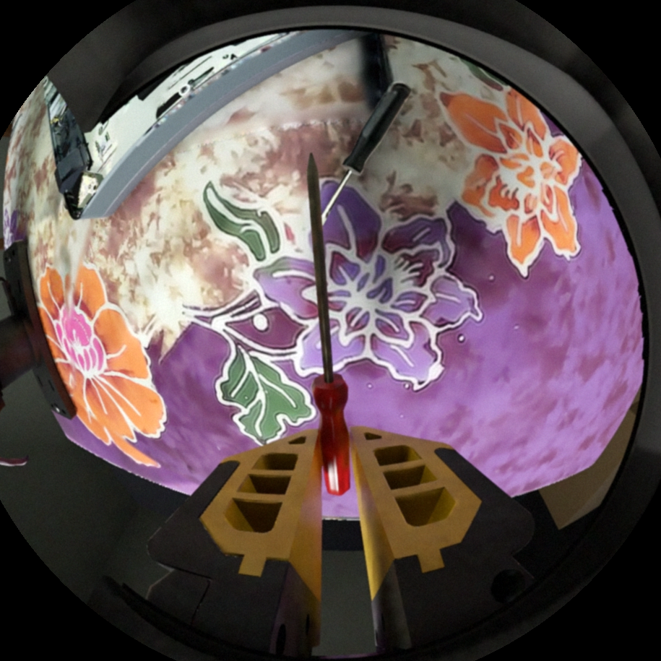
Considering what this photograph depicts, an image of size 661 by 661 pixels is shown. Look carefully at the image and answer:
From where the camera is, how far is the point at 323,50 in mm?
66

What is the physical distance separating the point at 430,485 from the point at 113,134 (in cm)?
18.3

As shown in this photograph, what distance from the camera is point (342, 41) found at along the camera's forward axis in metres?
0.063

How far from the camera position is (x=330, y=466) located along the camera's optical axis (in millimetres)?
82

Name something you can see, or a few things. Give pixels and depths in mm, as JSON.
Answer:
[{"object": "black handled screwdriver", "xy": [389, 105], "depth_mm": 73}, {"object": "red handled screwdriver", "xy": [333, 465], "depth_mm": 82}]

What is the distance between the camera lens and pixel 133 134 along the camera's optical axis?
0.067 meters

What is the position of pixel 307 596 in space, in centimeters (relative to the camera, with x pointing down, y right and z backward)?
(5.7, -0.4, -3.4)

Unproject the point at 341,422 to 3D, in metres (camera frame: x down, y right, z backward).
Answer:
(0.029, 0.003, -0.077)

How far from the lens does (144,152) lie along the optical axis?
0.074 meters

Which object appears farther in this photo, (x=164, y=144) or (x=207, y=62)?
(x=164, y=144)

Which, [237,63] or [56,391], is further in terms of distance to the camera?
[56,391]

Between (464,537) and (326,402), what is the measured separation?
0.164 ft

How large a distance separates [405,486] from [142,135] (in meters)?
0.161

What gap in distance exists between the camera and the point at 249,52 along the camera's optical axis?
2.20 inches

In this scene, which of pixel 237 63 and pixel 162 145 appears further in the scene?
pixel 162 145

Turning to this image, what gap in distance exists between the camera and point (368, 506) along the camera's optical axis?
51 millimetres

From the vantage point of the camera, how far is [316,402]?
0.072m

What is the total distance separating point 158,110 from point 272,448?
0.144m
